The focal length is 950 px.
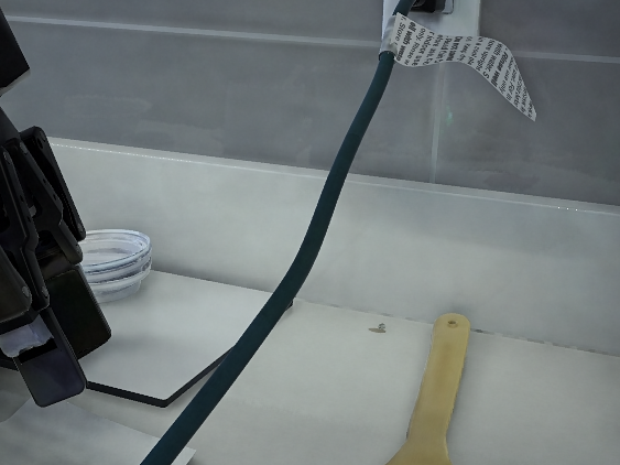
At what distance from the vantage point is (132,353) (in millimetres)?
632

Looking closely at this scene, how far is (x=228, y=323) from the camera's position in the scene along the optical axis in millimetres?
688

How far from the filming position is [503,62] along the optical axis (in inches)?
24.69

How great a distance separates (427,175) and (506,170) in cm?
5.8

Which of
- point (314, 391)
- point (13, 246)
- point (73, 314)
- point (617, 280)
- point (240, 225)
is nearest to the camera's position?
point (13, 246)

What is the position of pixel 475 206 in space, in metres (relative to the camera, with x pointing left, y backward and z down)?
(-0.119, -0.689, -0.019)

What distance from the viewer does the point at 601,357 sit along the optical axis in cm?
67.5

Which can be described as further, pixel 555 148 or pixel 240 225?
pixel 240 225

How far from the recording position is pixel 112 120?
0.798 meters

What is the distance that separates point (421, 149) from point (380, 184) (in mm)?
40

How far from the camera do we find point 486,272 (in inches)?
27.55

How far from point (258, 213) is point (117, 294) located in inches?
5.04

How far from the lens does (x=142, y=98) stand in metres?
0.782

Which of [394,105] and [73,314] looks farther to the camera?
[394,105]

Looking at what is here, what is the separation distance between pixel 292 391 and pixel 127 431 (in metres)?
0.121

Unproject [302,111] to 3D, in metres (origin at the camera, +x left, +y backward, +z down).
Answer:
(0.006, -0.736, -0.094)

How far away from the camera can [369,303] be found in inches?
29.12
